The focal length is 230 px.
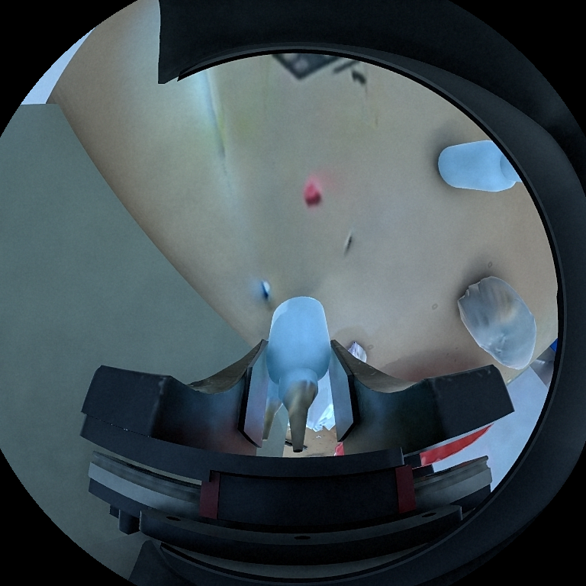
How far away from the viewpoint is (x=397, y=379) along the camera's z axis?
0.235ft

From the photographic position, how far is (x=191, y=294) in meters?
0.205

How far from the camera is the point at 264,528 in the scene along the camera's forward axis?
0.071ft

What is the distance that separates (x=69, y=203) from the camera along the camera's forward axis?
4.66 inches

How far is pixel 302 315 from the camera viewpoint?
5.58 inches

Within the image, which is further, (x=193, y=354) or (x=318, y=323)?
(x=193, y=354)

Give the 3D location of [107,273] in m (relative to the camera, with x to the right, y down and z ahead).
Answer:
(-0.143, -0.015, 0.136)

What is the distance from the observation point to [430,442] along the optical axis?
0.096 feet

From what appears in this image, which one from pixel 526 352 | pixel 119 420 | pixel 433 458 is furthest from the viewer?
pixel 433 458

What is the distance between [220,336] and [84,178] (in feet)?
0.715

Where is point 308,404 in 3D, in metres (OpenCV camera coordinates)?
(0.007, 0.051, 0.097)

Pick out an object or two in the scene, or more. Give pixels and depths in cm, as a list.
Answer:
- bottle (292,369): 11.2 cm

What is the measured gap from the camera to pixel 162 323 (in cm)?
16.1

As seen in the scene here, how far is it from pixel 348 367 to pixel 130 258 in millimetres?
188

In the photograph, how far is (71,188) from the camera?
12.2 centimetres

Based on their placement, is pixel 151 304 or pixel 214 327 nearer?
pixel 151 304

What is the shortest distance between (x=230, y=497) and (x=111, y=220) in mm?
227
